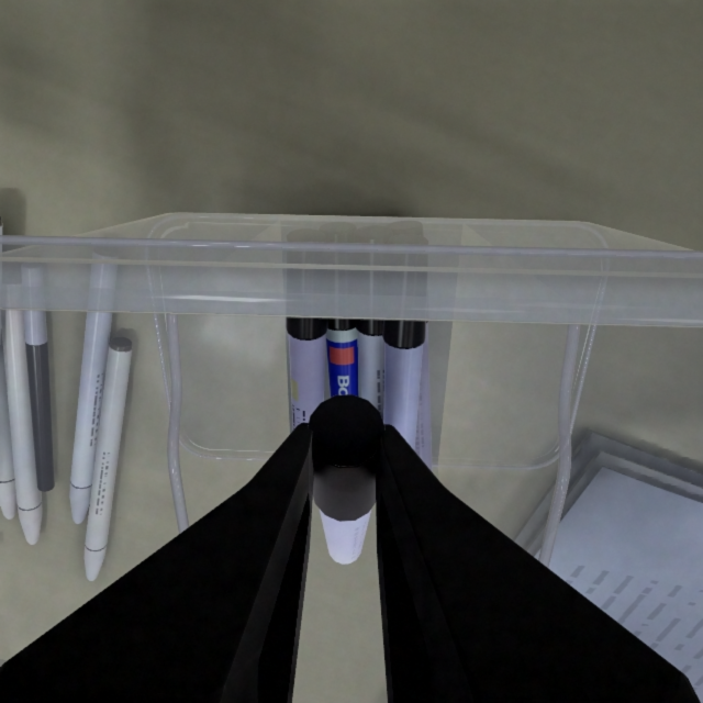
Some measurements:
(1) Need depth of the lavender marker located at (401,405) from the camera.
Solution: 24.4 centimeters
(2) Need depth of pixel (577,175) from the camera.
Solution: 23.3 centimeters
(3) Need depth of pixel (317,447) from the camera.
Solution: 10.8 centimeters
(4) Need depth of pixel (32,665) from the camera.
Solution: 4.5 centimeters
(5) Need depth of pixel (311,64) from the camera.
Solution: 21.8 centimeters
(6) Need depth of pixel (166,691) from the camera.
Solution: 4.3 centimeters
